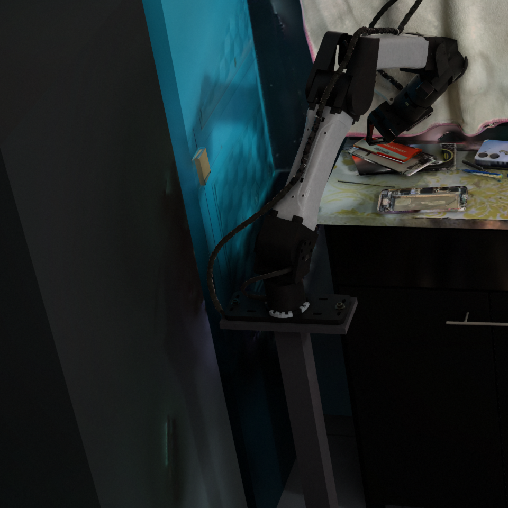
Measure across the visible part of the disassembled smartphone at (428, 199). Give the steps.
Actual size: about 15.7 cm
Edges: (378, 202), (467, 198)
Size in pixels = sqrt((467 - 378)^2 + (202 - 198)^2) = 89 px
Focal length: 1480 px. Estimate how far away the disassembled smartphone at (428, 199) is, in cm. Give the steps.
Depth = focal length * actual size / size in pixels = 1480 * 15.7 / 89 = 261.1 cm
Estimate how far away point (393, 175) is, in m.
2.71
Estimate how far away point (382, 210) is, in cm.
259.7
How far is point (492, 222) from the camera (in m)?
2.54
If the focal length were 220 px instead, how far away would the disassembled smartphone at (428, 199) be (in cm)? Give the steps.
Depth = focal length * actual size / size in pixels = 220 * 15.7 / 89 = 38.8 cm
